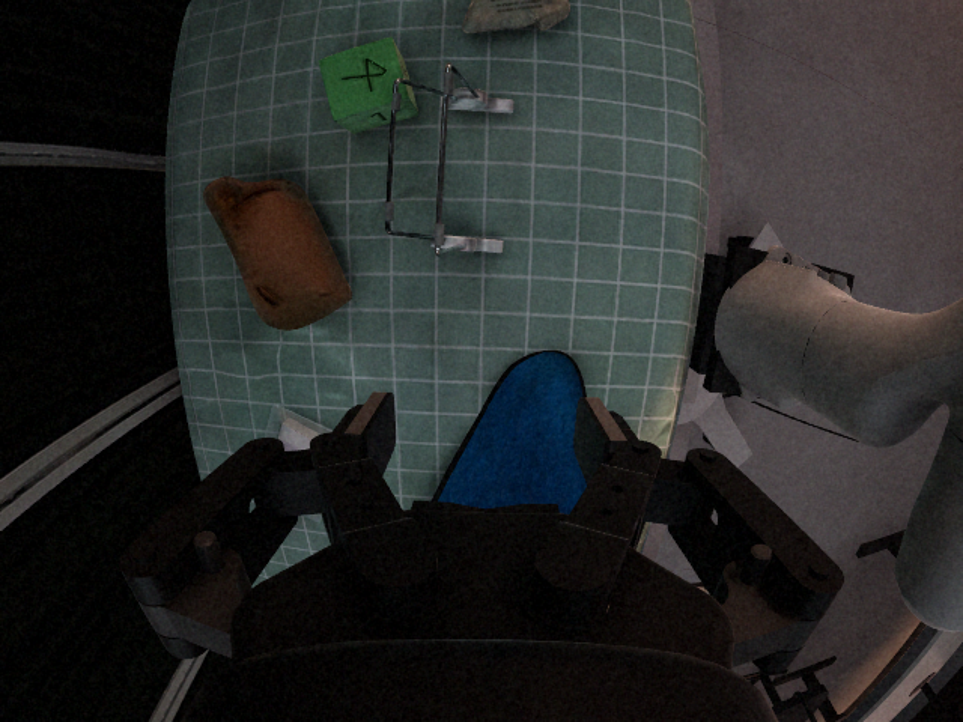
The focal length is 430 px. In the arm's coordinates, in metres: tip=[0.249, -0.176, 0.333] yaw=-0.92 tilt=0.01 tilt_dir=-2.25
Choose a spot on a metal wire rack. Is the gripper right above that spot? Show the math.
Metal wire rack: at (470, 244)
Where the gripper would land: (485, 294)
Gap right in the image ≈ -0.016 m
Gap up in the image ≈ 0.053 m
Image right, in the arm's axes = (cos(yaw), sin(yaw)) = (cos(-0.92), sin(-0.92)) = (0.606, -0.796)
Image up, in the arm's axes = (-sin(yaw), cos(yaw)) = (0.796, 0.606)
Move = gap right × image right + gap up × image up = -0.016 × (0.606, -0.796) + 0.053 × (0.796, 0.606) = (0.032, 0.045) m
Target = tip + move = (0.249, -0.176) + (0.032, 0.045) = (0.281, -0.131) m
Distance to move = √(0.032² + 0.045²) = 0.055 m
Lined up (within 0.02 m)? 0.055 ≥ 0.02, so no
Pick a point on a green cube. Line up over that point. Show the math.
Green cube: at (352, 98)
Where the gripper would land: (485, 294)
Gap right in the image ≈ -0.123 m
Gap up in the image ≈ 0.189 m
Image right, in the arm's axes = (cos(yaw), sin(yaw)) = (cos(-0.92), sin(-0.92)) = (0.606, -0.796)
Image up, in the arm's axes = (-sin(yaw), cos(yaw)) = (0.796, 0.606)
Move = gap right × image right + gap up × image up = -0.123 × (0.606, -0.796) + 0.189 × (0.796, 0.606) = (0.076, 0.212) m
Target = tip + move = (0.249, -0.176) + (0.076, 0.212) = (0.325, 0.036) m
Distance to move = √(0.076² + 0.212²) = 0.225 m
Lined up before the move (within 0.02 m)? 0.225 ≥ 0.02, so no
